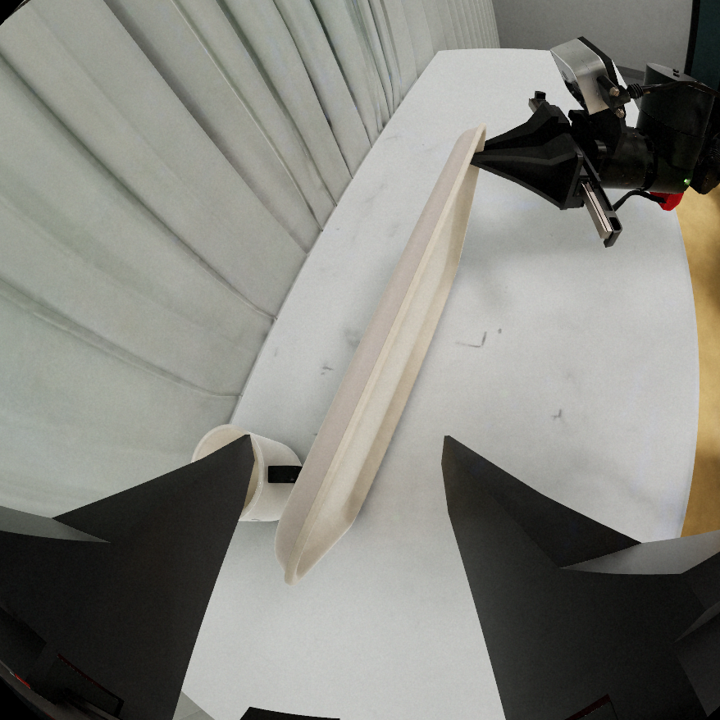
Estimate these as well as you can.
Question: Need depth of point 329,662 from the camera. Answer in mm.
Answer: 257 millimeters

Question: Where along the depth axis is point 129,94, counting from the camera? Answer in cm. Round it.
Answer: 19 centimeters

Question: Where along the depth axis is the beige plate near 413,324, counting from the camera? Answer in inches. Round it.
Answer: 11 inches

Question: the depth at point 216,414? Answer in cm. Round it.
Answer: 39 centimeters

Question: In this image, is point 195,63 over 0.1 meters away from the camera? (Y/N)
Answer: Y

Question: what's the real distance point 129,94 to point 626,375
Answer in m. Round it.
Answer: 0.54 meters

